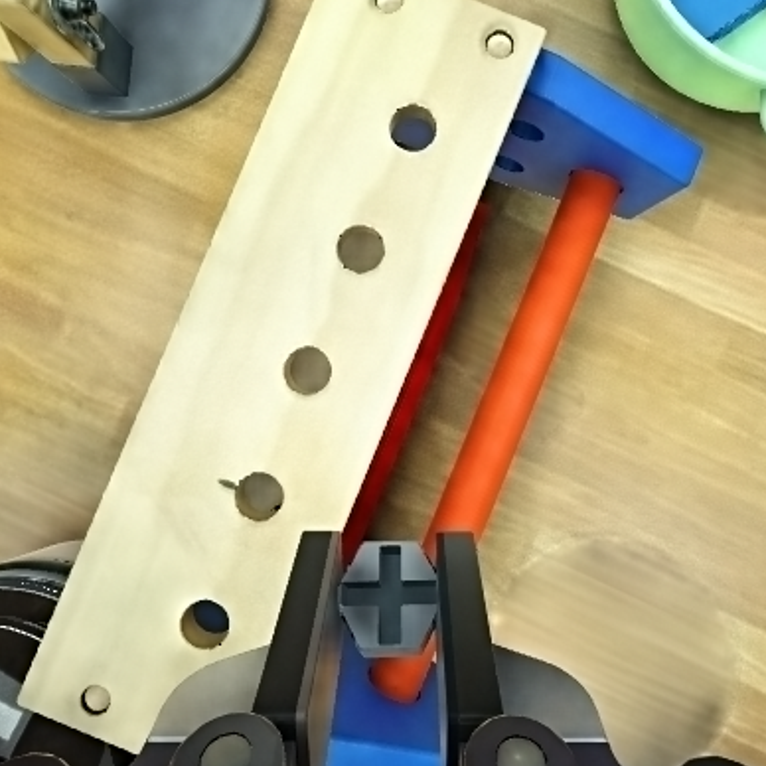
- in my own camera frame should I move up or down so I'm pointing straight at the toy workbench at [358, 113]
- Up.
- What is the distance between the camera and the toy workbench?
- 18.1 centimeters.
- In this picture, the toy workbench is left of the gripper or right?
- Left.
